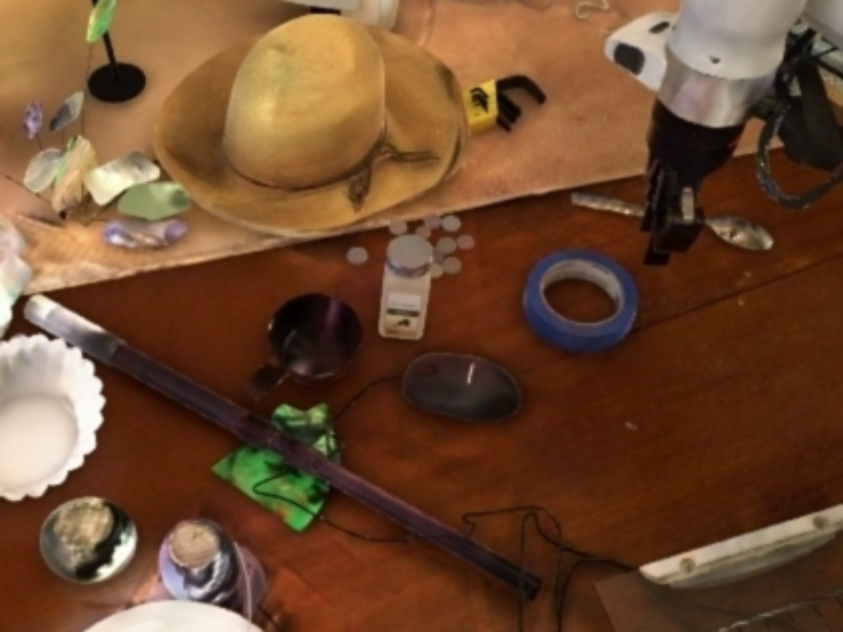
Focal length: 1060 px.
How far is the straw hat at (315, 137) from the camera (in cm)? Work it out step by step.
Physical size ≈ 22.3 cm
Opposite edges: (269, 30), (354, 227)
Size in pixels = √((354 − 269)² + (227 − 30)²) = 215 px
Depth = focal length × physical size ÷ size in pixels = 1060 × 22.3 ÷ 215 = 109.9 cm
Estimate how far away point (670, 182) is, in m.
0.91
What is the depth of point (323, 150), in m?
1.09
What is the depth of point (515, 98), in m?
1.25
